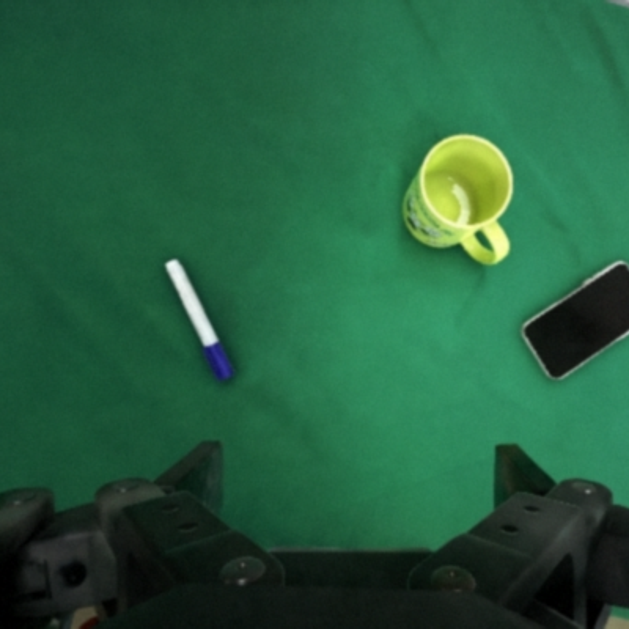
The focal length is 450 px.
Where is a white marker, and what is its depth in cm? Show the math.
Pixel: (176, 280)
Edges: (170, 261), (212, 344)
Span in pixels = √((212 − 170)² + (344 − 261)²) = 93 px
Physical span ≈ 9.4 cm
Distance from the camera = focal length × physical span / span in pixels = 450 × 9.4 / 93 = 45.5 cm
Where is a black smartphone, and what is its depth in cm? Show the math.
Pixel: (621, 312)
Edges: (569, 292), (605, 347)
Span in pixels = √((605 − 569)² + (347 − 292)²) = 66 px
Physical span ≈ 7.3 cm
Distance from the camera = focal length × physical span / span in pixels = 450 × 7.3 / 66 = 49.8 cm
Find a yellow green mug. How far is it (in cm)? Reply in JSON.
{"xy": [474, 191], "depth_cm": 48.9}
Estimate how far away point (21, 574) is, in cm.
8.6
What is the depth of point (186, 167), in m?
0.470
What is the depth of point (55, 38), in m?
0.459
